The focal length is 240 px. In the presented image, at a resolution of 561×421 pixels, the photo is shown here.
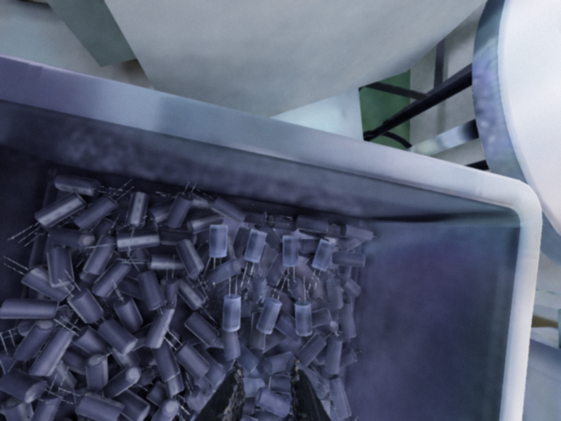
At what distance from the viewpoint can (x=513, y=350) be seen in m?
0.11

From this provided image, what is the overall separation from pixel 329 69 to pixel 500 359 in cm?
20.9

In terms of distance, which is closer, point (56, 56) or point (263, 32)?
point (263, 32)

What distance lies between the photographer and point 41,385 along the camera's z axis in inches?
6.15

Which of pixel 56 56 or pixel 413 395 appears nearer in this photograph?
pixel 413 395

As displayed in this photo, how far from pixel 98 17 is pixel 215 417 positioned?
0.21 meters

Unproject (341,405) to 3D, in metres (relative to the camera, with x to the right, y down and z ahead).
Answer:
(0.052, 0.165, 0.200)

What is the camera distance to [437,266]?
152 millimetres

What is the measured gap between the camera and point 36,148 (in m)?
0.14

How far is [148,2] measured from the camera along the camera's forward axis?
0.09 metres

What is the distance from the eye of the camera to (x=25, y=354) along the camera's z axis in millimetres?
160

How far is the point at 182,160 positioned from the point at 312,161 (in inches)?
2.48

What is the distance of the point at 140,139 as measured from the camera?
9.0cm

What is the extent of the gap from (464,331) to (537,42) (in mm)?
249

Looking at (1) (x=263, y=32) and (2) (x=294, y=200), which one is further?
(2) (x=294, y=200)

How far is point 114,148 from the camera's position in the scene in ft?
0.36

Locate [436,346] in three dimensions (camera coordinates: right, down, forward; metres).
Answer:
(0.094, 0.082, 0.143)

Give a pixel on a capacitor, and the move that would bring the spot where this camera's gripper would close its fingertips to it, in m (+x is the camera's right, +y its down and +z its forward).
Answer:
[184, 351], offset (-0.065, 0.030, 0.070)
